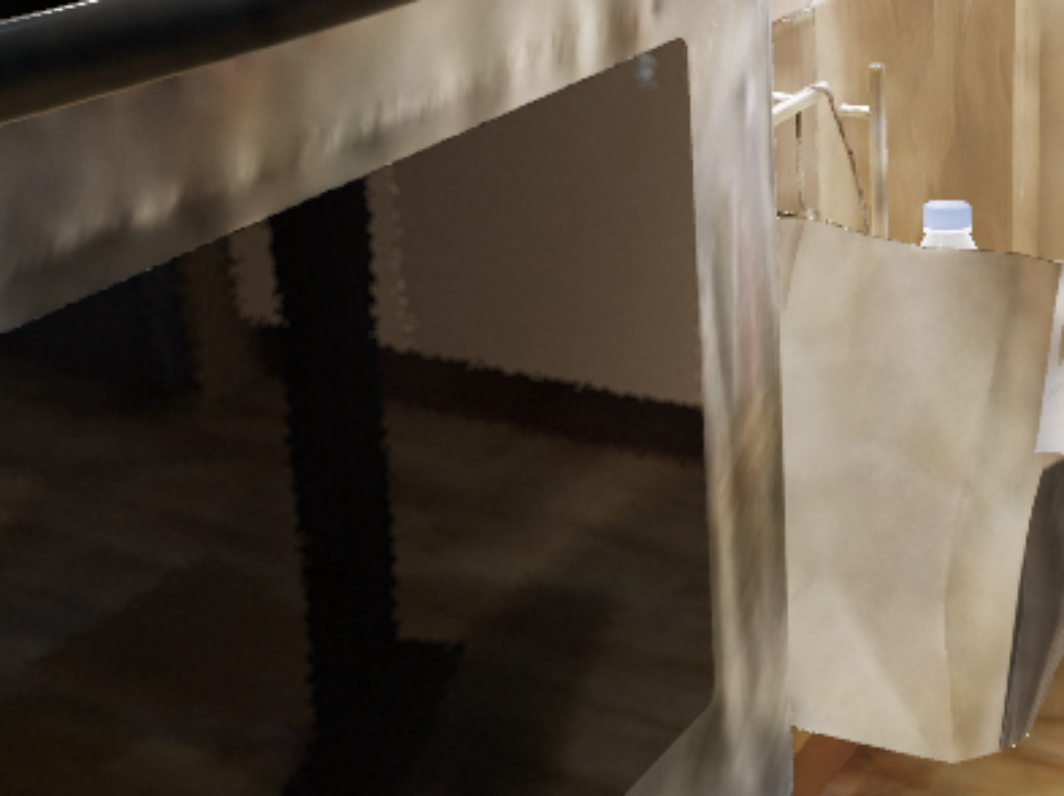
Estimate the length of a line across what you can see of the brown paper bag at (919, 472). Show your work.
Physical size ≈ 32.8 cm
Endpoints: (832, 735), (993, 252)
Size in pixels = √((993 − 832)² + (735 − 252)²) = 509 px
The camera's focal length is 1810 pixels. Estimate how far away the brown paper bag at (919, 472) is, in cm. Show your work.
Distance = focal length × physical size / size in pixels = 1810 × 32.8 / 509 = 116.6 cm
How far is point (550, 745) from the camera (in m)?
0.862
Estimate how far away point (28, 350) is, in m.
0.564
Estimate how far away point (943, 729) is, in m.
1.112
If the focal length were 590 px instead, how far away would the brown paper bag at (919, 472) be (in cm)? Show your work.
Distance = focal length × physical size / size in pixels = 590 × 32.8 / 509 = 38.0 cm
